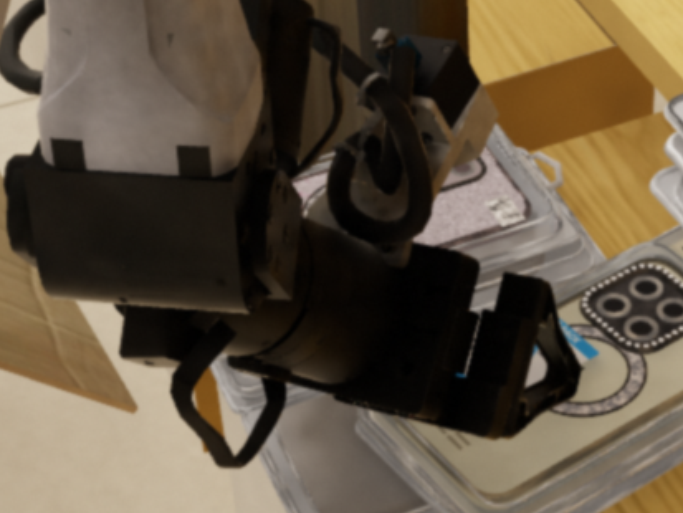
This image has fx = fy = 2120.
farther of pixel (374,424) and pixel (318,311) = Pixel (374,424)
real distance pixel (462,287) to pixel (124,81) = 0.21 m
Euclidean pixel (204,186)–pixel (381,224) = 0.16 m
